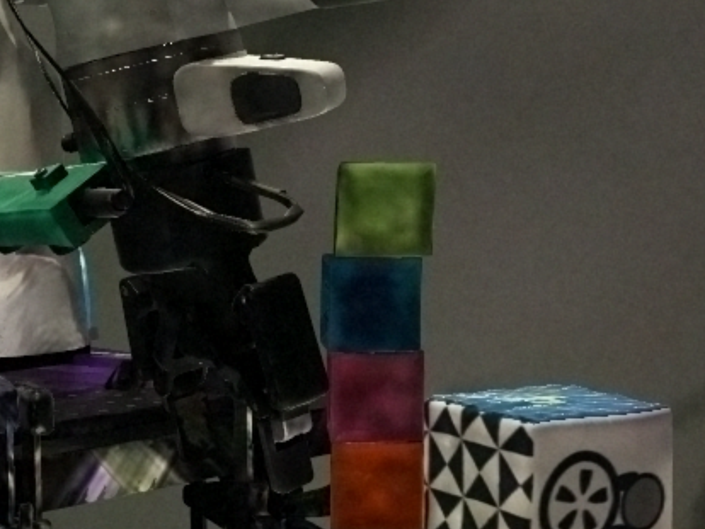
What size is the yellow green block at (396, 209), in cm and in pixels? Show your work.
Physical span ≈ 5.5 cm
Opposite edges: (335, 209), (433, 209)
Apparent span = 433 − 335 = 98 px
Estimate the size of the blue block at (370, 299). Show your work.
Physical span ≈ 5.3 cm
Opposite edges: (369, 351), (371, 256)
Apparent span = √((371 − 369)² + (351 − 256)²) = 95 px
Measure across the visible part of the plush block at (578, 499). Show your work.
Physical span ≈ 10.4 cm
Opposite edges: (424, 499), (672, 499)
Apparent span = 672 − 424 = 248 px
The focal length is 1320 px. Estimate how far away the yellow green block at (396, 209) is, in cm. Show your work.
Distance from the camera = focal length × physical span / apparent span = 1320 × 5.5 / 98 = 74.1 cm
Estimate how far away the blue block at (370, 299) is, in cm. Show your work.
Distance from the camera = focal length × physical span / apparent span = 1320 × 5.3 / 95 = 73.6 cm
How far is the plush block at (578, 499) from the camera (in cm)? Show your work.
Distance from the camera = focal length × physical span / apparent span = 1320 × 10.4 / 248 = 55.4 cm
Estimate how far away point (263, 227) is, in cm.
54.7
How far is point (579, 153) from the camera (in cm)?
170.7
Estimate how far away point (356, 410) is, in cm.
75.8
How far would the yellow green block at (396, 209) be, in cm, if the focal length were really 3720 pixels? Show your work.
Distance from the camera = focal length × physical span / apparent span = 3720 × 5.5 / 98 = 208.8 cm
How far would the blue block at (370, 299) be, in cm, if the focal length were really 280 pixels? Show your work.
Distance from the camera = focal length × physical span / apparent span = 280 × 5.3 / 95 = 15.6 cm
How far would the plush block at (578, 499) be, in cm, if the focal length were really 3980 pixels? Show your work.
Distance from the camera = focal length × physical span / apparent span = 3980 × 10.4 / 248 = 166.9 cm
